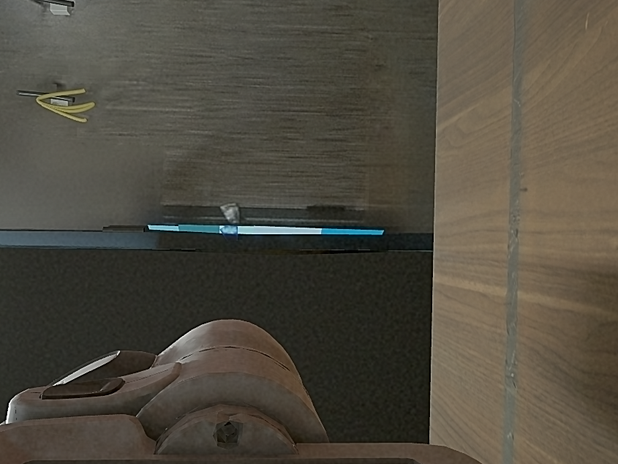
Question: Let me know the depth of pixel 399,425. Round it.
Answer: 6 ft

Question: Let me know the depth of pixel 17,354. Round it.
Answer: 5 ft

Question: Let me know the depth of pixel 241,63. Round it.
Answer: 6 ft

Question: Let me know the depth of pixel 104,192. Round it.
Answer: 6 ft

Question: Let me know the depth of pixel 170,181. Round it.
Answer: 6 ft

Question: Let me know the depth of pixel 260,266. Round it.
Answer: 6 ft

